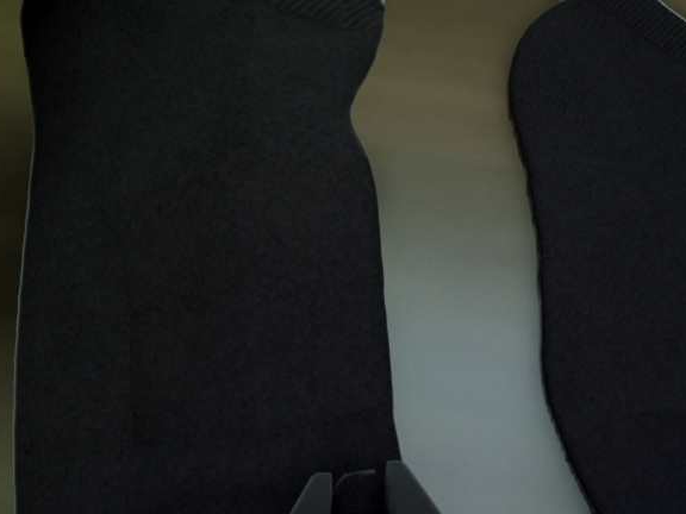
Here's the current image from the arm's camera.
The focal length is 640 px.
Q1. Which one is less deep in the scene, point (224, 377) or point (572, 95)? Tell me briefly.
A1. point (224, 377)

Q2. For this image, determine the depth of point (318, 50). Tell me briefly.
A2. Estimated at 140 millimeters.

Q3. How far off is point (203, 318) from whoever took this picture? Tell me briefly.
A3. Approximately 124 millimeters.

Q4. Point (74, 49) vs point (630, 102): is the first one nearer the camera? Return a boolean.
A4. true

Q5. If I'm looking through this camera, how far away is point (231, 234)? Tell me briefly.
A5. It's roughly 121 millimeters from the lens.

